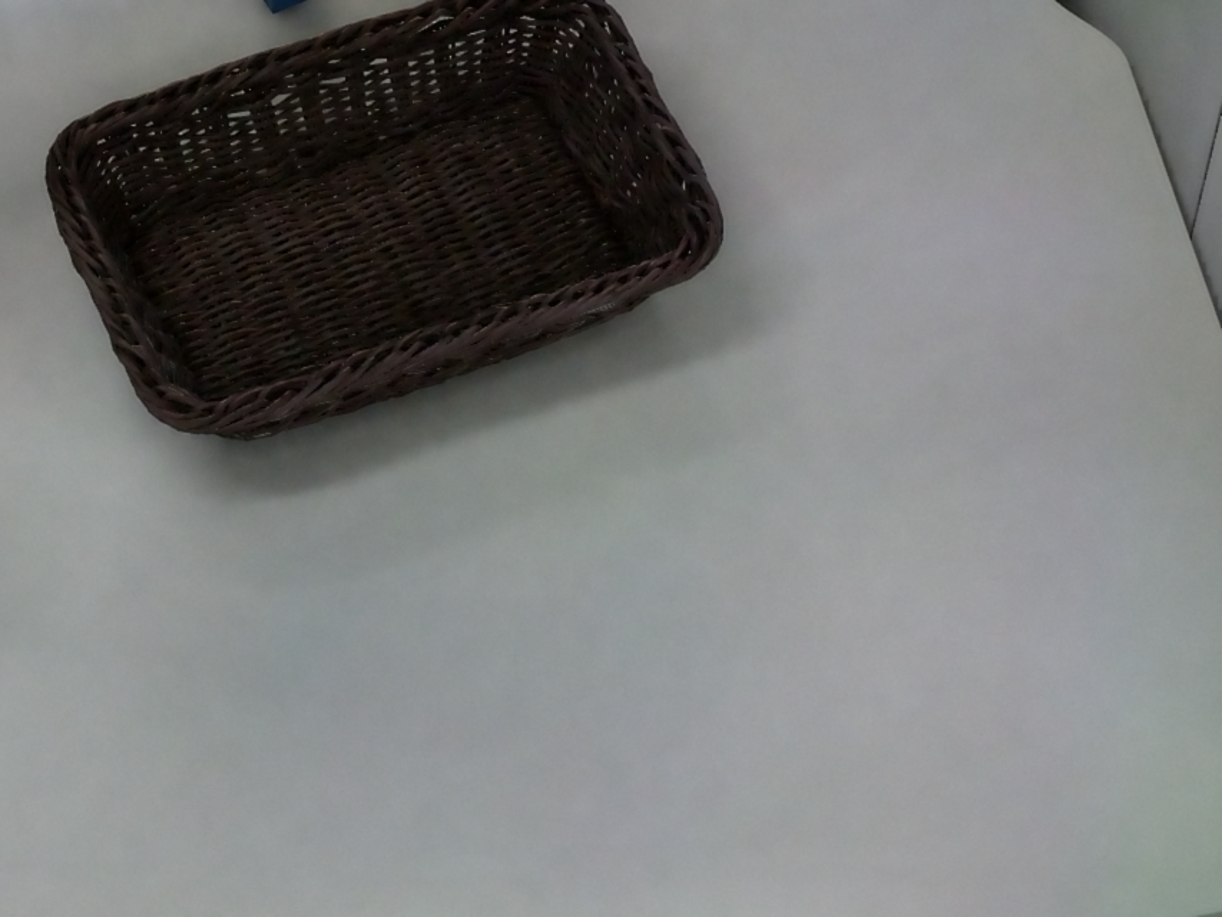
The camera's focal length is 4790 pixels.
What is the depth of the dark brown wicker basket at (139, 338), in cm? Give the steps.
True span ~ 29.7 cm
Edges: (94, 303), (668, 111)
Span in pixels = sqrt((668 - 94)**2 + (303 - 111)**2) = 605 px
Depth = focal length * true span / span in pixels = 4790 * 29.7 / 605 = 235.1 cm
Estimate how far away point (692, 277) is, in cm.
228.4
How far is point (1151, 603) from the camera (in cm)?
226.0
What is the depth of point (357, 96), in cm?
236.4
